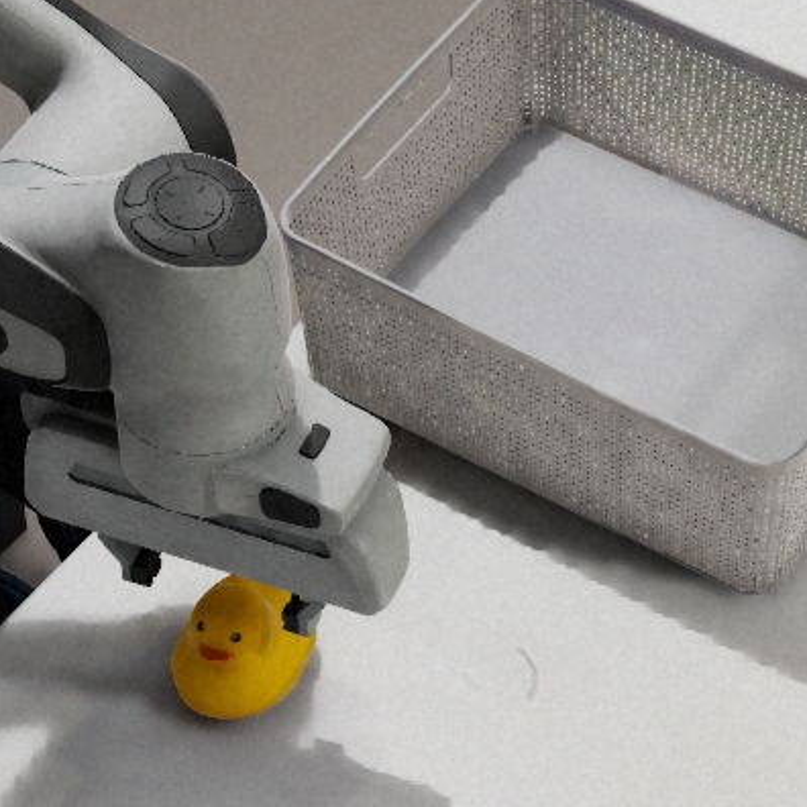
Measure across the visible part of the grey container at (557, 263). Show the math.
Physical size ≈ 30.1 cm
Edges: (518, 484), (736, 42)
Apparent size = sqrt((736 - 518)^2 + (484 - 42)^2) = 493 px
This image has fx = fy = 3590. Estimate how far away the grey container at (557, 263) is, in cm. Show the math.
Depth = focal length * physical size / apparent size = 3590 * 30.1 / 493 = 219.2 cm
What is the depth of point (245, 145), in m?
3.307
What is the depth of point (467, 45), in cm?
215.3
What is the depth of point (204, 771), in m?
1.888
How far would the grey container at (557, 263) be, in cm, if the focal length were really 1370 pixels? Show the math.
Depth = focal length * physical size / apparent size = 1370 * 30.1 / 493 = 83.6 cm
